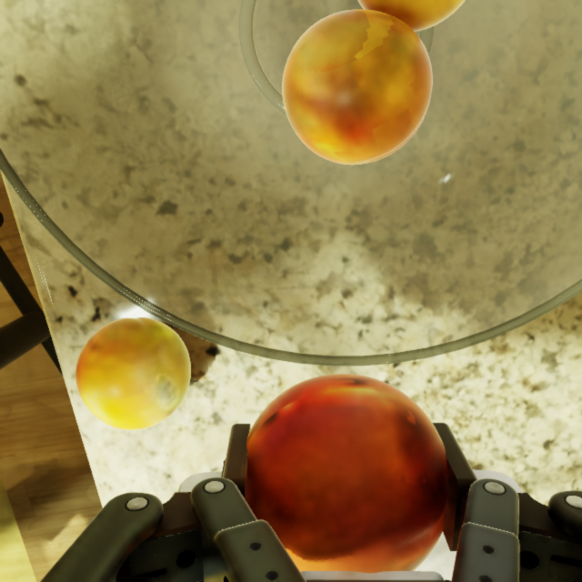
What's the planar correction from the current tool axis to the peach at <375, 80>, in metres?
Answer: Shift 0.017 metres to the right and 0.127 metres up.
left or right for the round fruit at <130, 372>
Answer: Left.
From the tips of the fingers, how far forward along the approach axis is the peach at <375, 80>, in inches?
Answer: Roughly 2.1 inches ahead of the tips.
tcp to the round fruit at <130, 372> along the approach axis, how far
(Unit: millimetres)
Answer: 85 millimetres along the approach axis.
